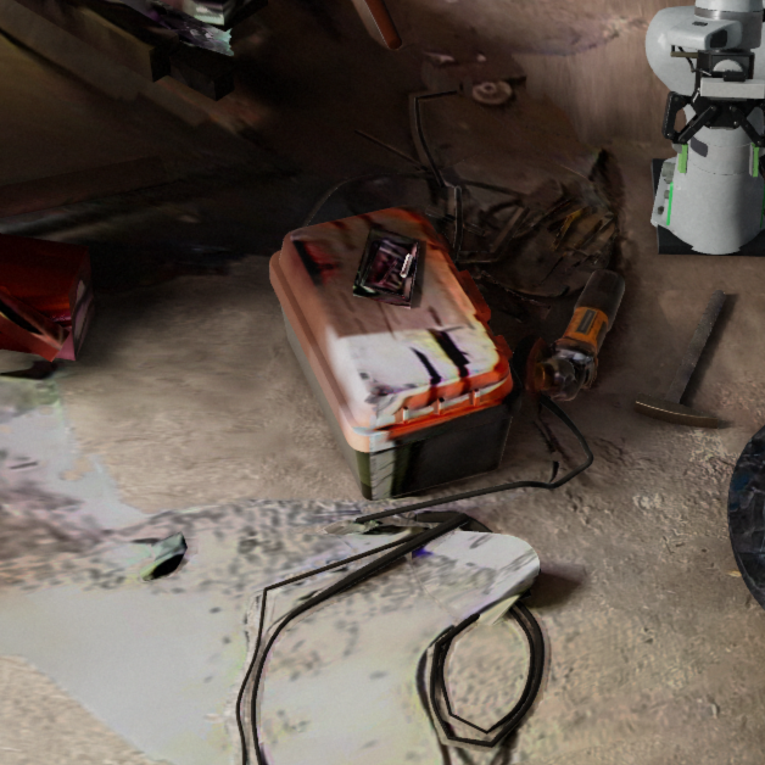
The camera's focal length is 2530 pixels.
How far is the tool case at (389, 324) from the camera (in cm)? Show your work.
True span ≈ 40.4 cm
Edges: (339, 219), (463, 478)
Apparent span = √((463 − 339)² + (478 − 219)²) = 287 px
Depth = focal length × true span / apparent span = 2530 × 40.4 / 287 = 356.1 cm
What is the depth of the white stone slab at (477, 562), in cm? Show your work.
True span ≈ 12.9 cm
Edges: (438, 602), (506, 534)
Apparent span = √((506 − 438)² + (602 − 534)²) = 96 px
Depth = focal length × true span / apparent span = 2530 × 12.9 / 96 = 340.0 cm
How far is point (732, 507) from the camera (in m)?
3.372
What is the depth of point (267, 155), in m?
3.932
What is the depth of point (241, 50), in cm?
412.2
